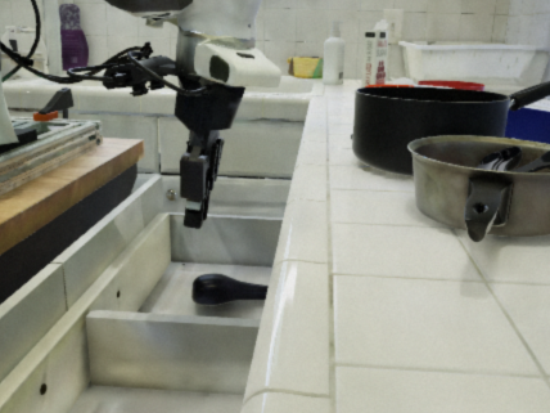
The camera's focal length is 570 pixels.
Operator: Can you tell how far the spot at pixel column 506, row 22 is from the camera in mm? Leave out the unit.
Robot: 1899
Operator: Can you tell how far the white bottle at pixel column 334, row 61 is from the camera in mm? Leave out the unit.
Robot: 1725
Operator: Can you tell how far the spot at pixel column 80, row 323 is from the camera in mm? Leave out the unit.
Robot: 550
Operator: Can you tell how far the spot at pixel column 228, row 183 is from the camera in mm? Leave out the unit.
Robot: 1503
Operator: Can you tell how far the spot at pixel column 104, row 14 is from the camera in mm? Leave out the unit.
Robot: 2017
